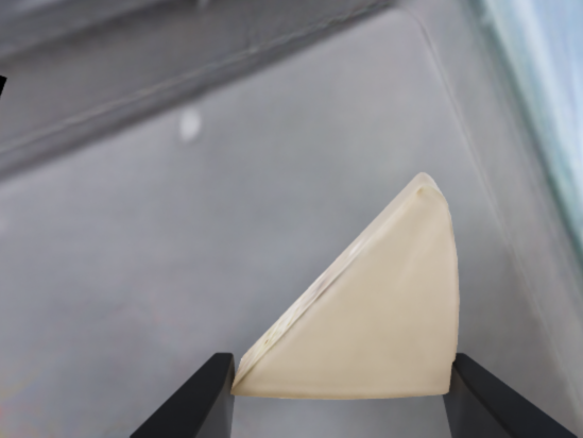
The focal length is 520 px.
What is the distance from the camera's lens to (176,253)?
0.152 meters

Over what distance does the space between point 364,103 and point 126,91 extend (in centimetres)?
7.4

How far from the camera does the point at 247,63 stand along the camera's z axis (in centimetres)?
16.0

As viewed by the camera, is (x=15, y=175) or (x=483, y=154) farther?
(x=483, y=154)

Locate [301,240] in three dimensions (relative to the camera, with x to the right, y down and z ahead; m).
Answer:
(0.003, 0.007, 0.164)

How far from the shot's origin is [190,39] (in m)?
0.157

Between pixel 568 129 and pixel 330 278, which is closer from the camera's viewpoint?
pixel 330 278

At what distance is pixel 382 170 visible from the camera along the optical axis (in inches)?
6.84

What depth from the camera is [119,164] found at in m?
0.148

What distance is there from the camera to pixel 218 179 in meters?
0.156

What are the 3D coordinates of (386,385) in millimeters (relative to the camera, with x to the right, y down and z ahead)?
(20, 36, 112)

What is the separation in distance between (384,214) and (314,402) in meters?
0.079

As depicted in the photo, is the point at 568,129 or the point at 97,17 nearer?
the point at 97,17

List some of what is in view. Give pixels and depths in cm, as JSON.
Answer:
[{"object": "tofu triangle", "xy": [369, 336], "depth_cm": 10.9}]

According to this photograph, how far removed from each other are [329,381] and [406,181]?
0.283 ft

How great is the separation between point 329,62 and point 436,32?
0.044 meters

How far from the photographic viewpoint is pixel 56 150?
143mm

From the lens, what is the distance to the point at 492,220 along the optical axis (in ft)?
0.614
